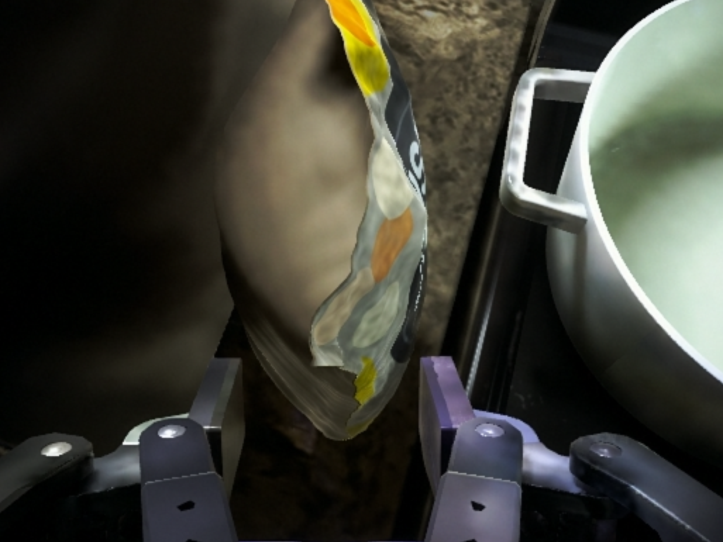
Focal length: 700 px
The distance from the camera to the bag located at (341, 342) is 20.2 centimetres.
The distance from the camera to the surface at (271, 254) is 26.0 centimetres.
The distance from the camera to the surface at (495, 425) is 13.0 centimetres.
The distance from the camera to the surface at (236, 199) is 28.2 centimetres.
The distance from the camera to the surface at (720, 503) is 10.8 centimetres.
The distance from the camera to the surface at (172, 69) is 25.4 centimetres.
